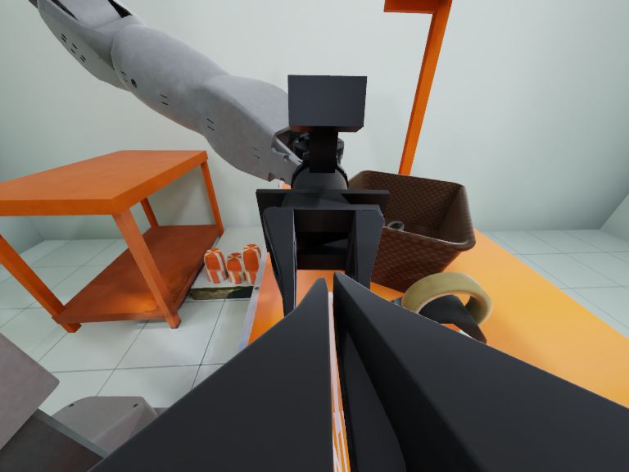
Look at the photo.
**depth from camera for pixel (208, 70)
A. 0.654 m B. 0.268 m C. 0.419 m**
B

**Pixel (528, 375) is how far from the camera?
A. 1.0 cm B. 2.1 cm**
B

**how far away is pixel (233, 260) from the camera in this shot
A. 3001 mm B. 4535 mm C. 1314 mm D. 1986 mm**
C

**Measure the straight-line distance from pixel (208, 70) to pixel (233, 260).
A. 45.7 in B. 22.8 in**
A

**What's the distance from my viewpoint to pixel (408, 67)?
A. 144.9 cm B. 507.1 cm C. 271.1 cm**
A

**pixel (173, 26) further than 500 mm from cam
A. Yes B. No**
A

